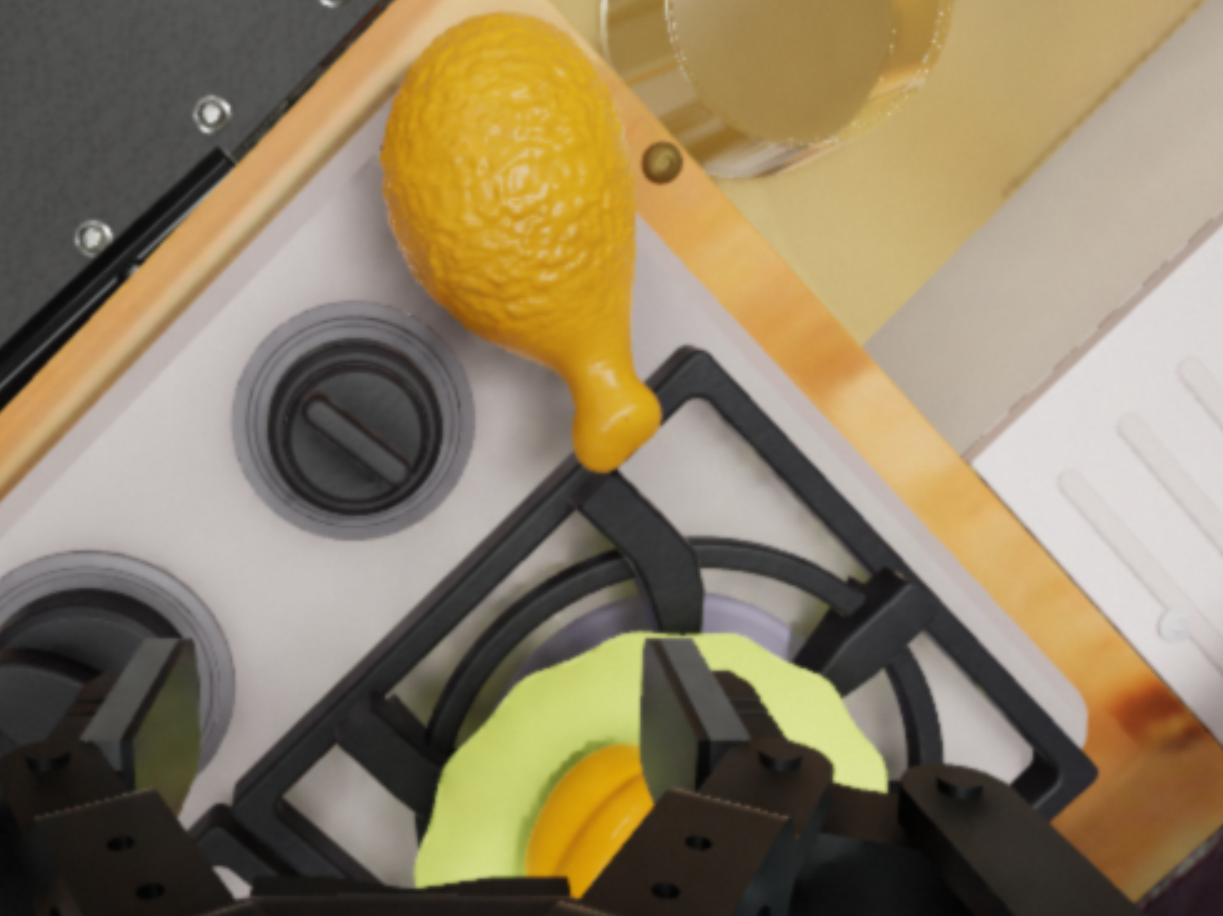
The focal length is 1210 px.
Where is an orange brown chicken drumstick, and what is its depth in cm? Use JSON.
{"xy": [553, 276], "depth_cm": 21.9}
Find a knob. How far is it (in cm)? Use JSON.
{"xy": [368, 389], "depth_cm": 24.6}
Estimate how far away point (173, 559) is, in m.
0.27
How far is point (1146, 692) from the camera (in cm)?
31.1
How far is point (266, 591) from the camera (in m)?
0.27
